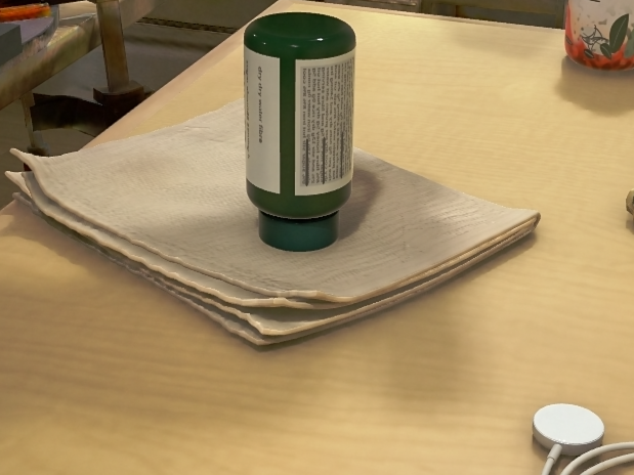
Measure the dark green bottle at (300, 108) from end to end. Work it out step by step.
Real span ≈ 9.5 cm
Edges: (300, 12), (300, 220)
Apparent span = 220 − 12 = 208 px
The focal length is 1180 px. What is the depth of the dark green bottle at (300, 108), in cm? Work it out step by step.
Depth = focal length × real span / apparent span = 1180 × 9.5 / 208 = 53.9 cm
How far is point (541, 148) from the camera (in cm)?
72.1
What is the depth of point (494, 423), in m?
0.463
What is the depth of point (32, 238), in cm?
58.7
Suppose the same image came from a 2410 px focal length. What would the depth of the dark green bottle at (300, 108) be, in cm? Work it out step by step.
Depth = focal length × real span / apparent span = 2410 × 9.5 / 208 = 110.1 cm
